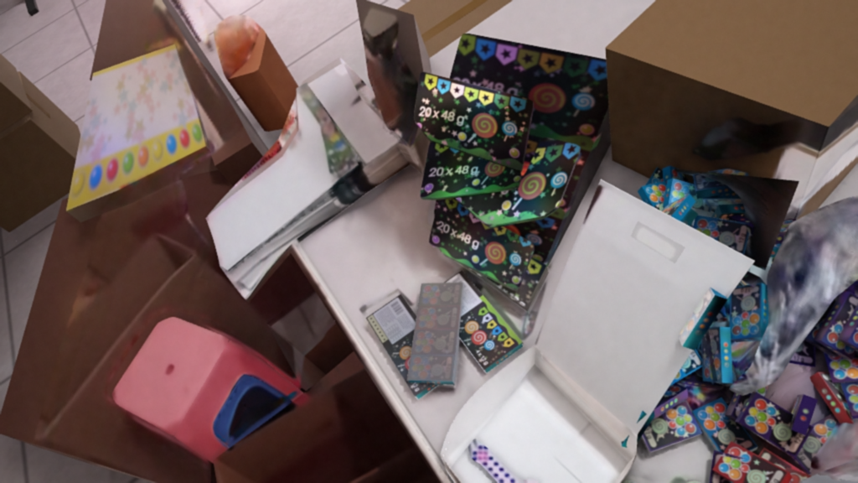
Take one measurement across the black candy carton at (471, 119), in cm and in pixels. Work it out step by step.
Real size ≈ 11.9 cm
Edges: (463, 151), (480, 86)
Apparent size = √((480 - 463)² + (151 - 86)²) = 67 px
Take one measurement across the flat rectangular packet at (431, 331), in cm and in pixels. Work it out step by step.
Real size ≈ 8.1 cm
Edges: (414, 330), (459, 334)
Apparent size = √((459 - 414)² + (334 - 330)²) = 45 px
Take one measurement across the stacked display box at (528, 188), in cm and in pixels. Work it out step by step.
Real size ≈ 20.3 cm
Edges: (481, 221), (579, 153)
Apparent size = √((579 - 481)² + (221 - 153)²) = 119 px
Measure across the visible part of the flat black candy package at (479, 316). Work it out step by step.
Real size ≈ 7.5 cm
Edges: (459, 332), (493, 307)
Apparent size = √((493 - 459)² + (332 - 307)²) = 42 px
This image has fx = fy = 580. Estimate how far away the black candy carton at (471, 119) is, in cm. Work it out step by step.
Distance from the camera = focal length × real size / apparent size = 580 × 11.9 / 67 = 103.0 cm
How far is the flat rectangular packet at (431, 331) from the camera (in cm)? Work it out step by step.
Distance from the camera = focal length × real size / apparent size = 580 × 8.1 / 45 = 104.4 cm
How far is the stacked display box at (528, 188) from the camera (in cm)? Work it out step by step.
Distance from the camera = focal length × real size / apparent size = 580 × 20.3 / 119 = 98.9 cm
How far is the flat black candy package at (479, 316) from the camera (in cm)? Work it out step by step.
Distance from the camera = focal length × real size / apparent size = 580 × 7.5 / 42 = 103.6 cm
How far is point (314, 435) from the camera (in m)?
1.25
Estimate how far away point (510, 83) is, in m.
1.17
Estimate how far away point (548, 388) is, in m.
0.92
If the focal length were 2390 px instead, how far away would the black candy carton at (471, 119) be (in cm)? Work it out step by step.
Distance from the camera = focal length × real size / apparent size = 2390 × 11.9 / 67 = 424.5 cm
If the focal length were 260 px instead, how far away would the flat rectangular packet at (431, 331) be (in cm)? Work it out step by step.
Distance from the camera = focal length × real size / apparent size = 260 × 8.1 / 45 = 46.8 cm
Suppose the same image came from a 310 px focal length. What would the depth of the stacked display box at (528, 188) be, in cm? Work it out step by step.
Distance from the camera = focal length × real size / apparent size = 310 × 20.3 / 119 = 52.9 cm
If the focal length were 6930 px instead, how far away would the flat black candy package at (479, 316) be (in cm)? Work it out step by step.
Distance from the camera = focal length × real size / apparent size = 6930 × 7.5 / 42 = 1237.5 cm
